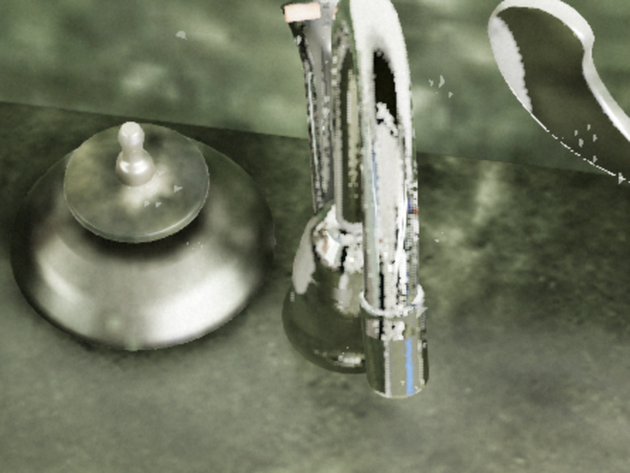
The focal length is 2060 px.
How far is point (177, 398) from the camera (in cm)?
59.3
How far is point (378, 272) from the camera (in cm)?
44.6
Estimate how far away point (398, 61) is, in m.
0.446
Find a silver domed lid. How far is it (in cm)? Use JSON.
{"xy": [176, 242], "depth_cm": 59.7}
